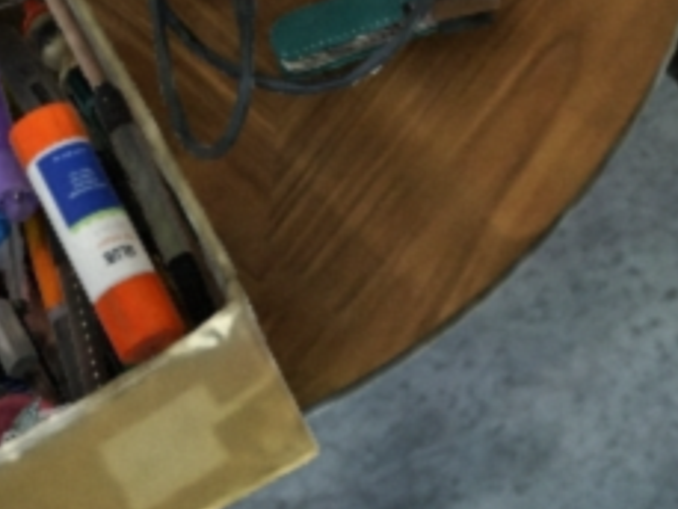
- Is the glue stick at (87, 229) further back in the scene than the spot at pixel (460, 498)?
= Nope.
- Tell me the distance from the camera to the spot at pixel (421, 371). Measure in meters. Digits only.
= 3.43
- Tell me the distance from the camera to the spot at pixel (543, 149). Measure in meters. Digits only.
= 2.89
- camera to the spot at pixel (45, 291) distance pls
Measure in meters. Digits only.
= 2.84
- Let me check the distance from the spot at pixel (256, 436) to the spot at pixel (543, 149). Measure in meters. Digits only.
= 0.17
